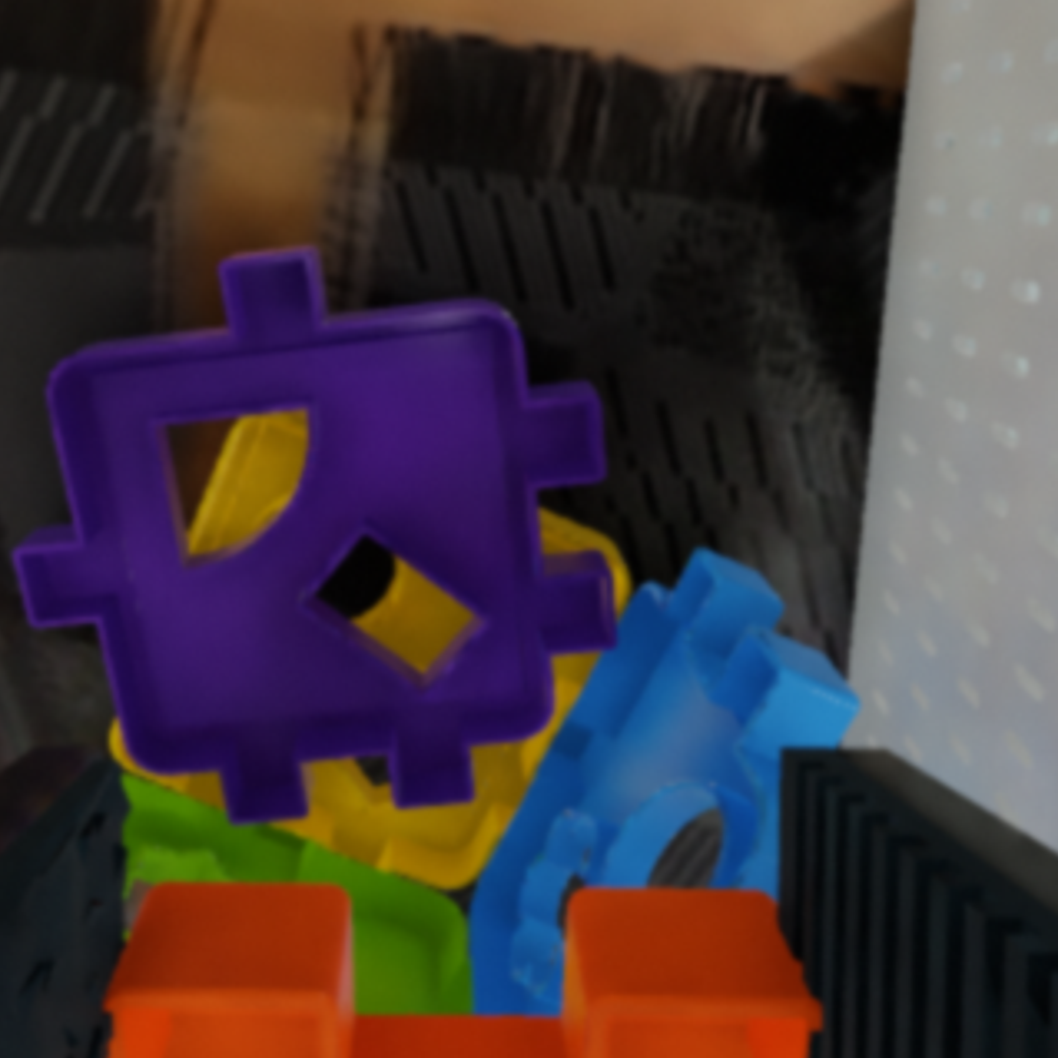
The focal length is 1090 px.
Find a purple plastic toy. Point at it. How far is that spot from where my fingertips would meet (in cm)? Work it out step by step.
Where the fingertips would meet: at (458, 890), depth ≈ 9.0 cm
Purple plastic toy: at (177, 648), depth ≈ 24.0 cm
Ahead = object depth − fingertip depth = 24.0 − 9.0 = 15.0 cm
Right of the fingertips ≈ -5.6 cm
Down from the fingertips ≈ 0.0 cm
Total distance = √(ahead² + right² + down²) = √(15.0² + (-5.6)² + 0.0²) = 16.0 cm
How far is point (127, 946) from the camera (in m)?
0.09
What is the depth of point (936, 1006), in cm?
6.2
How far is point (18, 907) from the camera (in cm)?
6.4
